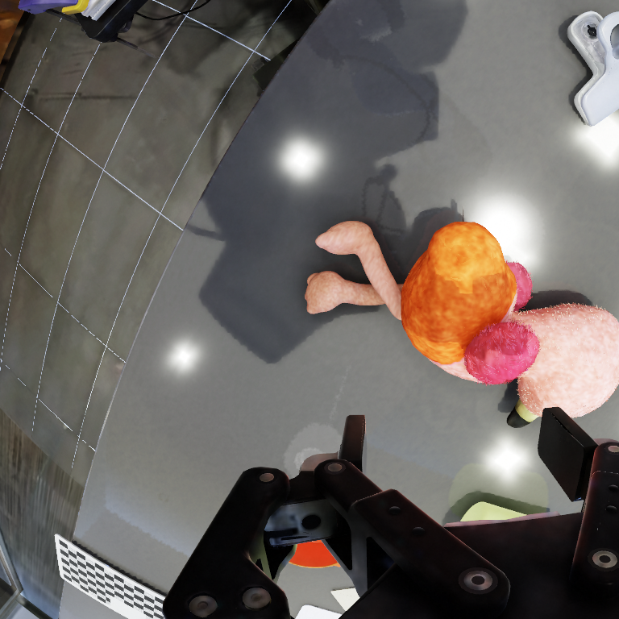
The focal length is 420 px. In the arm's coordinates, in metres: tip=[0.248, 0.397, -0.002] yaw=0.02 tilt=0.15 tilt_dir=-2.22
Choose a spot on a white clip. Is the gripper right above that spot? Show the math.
White clip: at (609, 68)
Spot straight below the gripper: (442, 345)
Offset right in the picture ≈ 0.117 m
Offset up in the picture ≈ 0.182 m
Picture right, in the arm's axes = (cos(yaw), sin(yaw)) = (cos(0.02), sin(0.02)) = (1.000, 0.020)
Picture up, in the arm's axes = (-sin(yaw), cos(yaw)) = (-0.020, 1.000)
Move = offset right × picture right + offset up × picture up = 0.117 × (1.000, 0.020) + 0.182 × (-0.020, 1.000) = (0.113, 0.184) m
New position = tip + move = (0.248, 0.397) + (0.113, 0.184) = (0.361, 0.581) m
Length of the move = √(0.113² + 0.184²) = 0.216 m
Lined up (within 0.02 m)? 0.216 ≥ 0.02, so no
